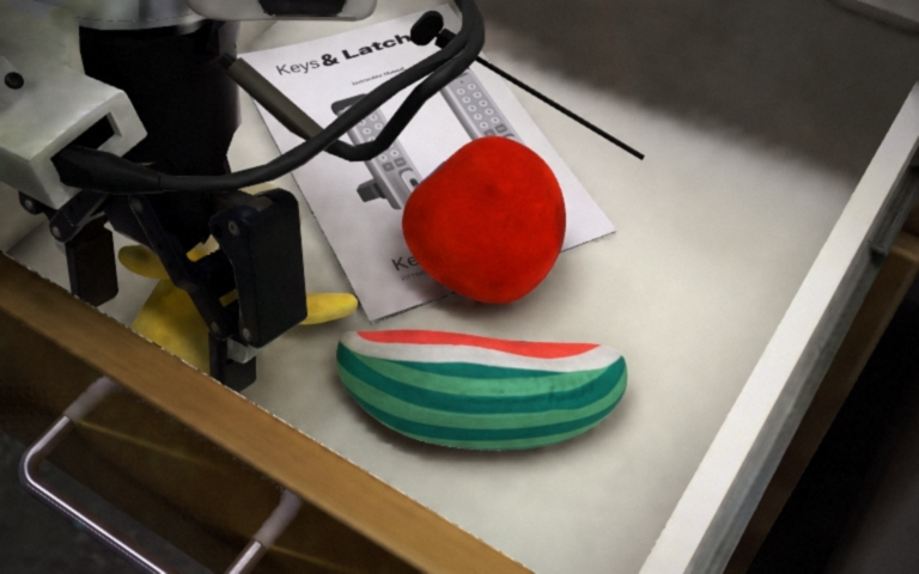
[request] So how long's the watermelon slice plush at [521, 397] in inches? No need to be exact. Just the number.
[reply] 5
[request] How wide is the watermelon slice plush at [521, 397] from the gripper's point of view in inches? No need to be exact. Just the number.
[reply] 2
